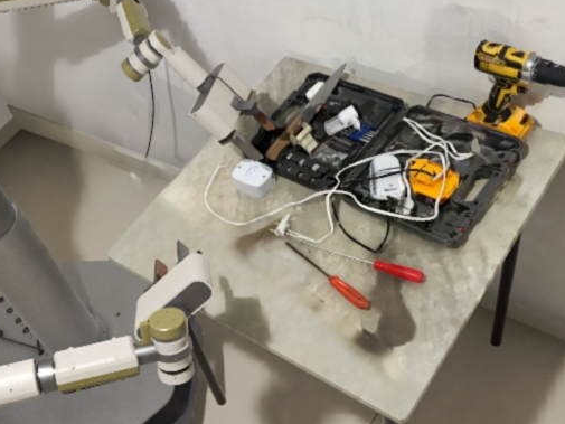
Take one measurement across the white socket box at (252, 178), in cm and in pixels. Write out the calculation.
True size ≈ 9.6 cm
Edges: (234, 171), (273, 186)
Apparent size = √((273 − 234)² + (186 − 171)²) = 42 px
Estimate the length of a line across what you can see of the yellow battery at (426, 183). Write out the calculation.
True size ≈ 10.0 cm
Edges: (426, 159), (426, 205)
Apparent size = 205 − 159 = 46 px
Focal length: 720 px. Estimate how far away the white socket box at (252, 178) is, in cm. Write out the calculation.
Depth = focal length × true size / apparent size = 720 × 9.6 / 42 = 164.6 cm
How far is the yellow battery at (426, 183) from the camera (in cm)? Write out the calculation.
Depth = focal length × true size / apparent size = 720 × 10.0 / 46 = 156.5 cm
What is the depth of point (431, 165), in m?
1.496
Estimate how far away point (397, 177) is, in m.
1.505
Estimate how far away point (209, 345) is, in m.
2.393
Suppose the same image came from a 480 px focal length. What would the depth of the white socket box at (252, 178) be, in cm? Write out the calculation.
Depth = focal length × true size / apparent size = 480 × 9.6 / 42 = 109.7 cm
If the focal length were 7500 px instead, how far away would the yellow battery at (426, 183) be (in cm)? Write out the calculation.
Depth = focal length × true size / apparent size = 7500 × 10.0 / 46 = 1630.4 cm
